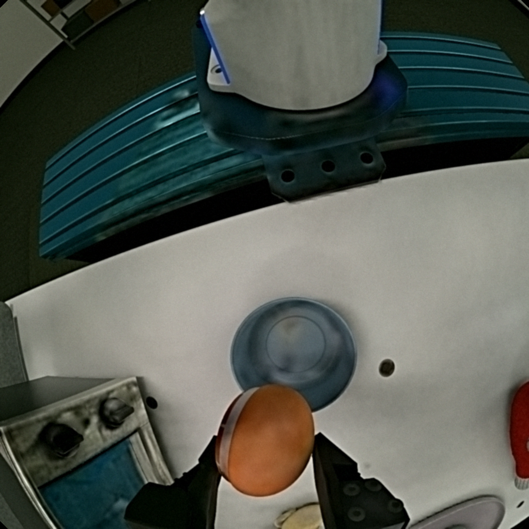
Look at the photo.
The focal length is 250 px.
> From the wrist camera view, is the blue-grey bowl at x=304, y=352 on the gripper's left side?
No
> Would the gripper still be short of the blue-grey bowl at x=304, y=352 after advancing 7 centimeters in the direction it points?
Yes
